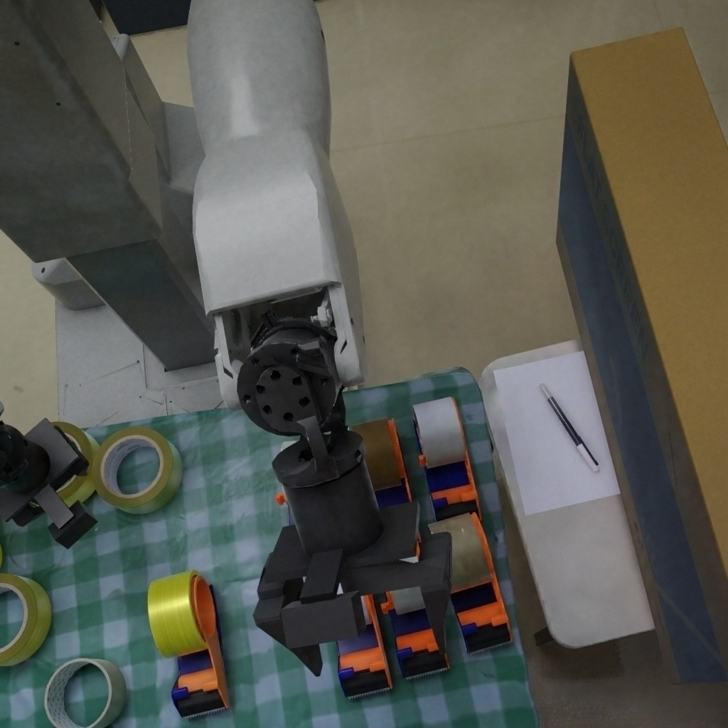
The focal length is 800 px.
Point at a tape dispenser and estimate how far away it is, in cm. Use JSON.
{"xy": [487, 606], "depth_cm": 97.2}
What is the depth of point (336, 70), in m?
1.869
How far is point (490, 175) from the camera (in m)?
1.722
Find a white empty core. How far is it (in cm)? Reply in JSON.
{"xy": [57, 710], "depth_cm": 96.8}
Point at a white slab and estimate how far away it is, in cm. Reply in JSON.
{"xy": [592, 543], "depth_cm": 102.3}
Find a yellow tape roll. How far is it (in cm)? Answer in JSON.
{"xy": [172, 601], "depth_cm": 93.1}
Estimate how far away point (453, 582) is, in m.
0.929
